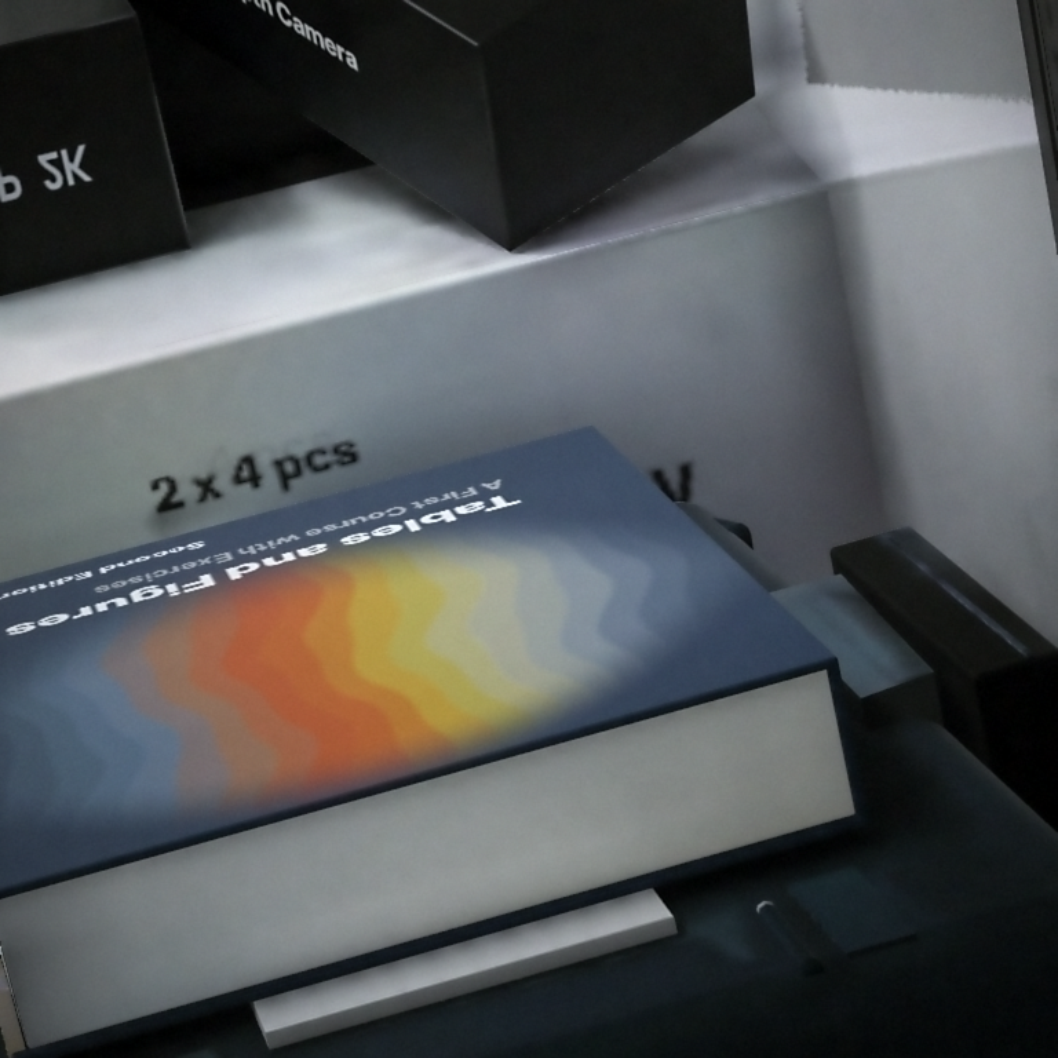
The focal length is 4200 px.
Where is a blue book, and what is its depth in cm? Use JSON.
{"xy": [153, 758], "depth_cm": 98.0}
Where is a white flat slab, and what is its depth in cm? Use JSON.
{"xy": [482, 955], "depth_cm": 93.6}
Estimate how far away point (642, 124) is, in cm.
125.4
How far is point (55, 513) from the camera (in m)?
1.22
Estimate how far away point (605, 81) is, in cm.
123.3
